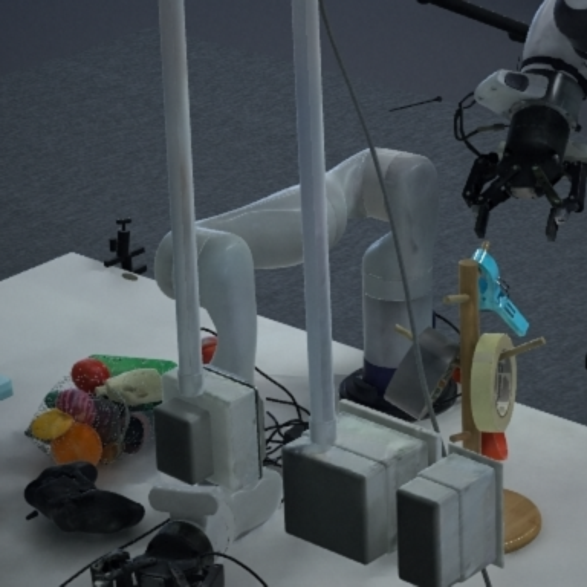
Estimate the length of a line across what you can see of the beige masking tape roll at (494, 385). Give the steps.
Physical span ~ 11.7 cm
Opposite edges: (493, 333), (493, 432)
Span in the image = 432 - 333 = 99 px
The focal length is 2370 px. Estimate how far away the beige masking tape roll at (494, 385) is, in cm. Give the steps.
Depth = focal length * physical span / span in the image = 2370 * 11.7 / 99 = 280.1 cm
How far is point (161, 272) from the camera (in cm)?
274.2
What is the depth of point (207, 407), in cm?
239.5
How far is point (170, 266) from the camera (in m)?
2.733
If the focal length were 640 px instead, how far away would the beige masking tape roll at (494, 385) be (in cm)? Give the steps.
Depth = focal length * physical span / span in the image = 640 * 11.7 / 99 = 75.6 cm
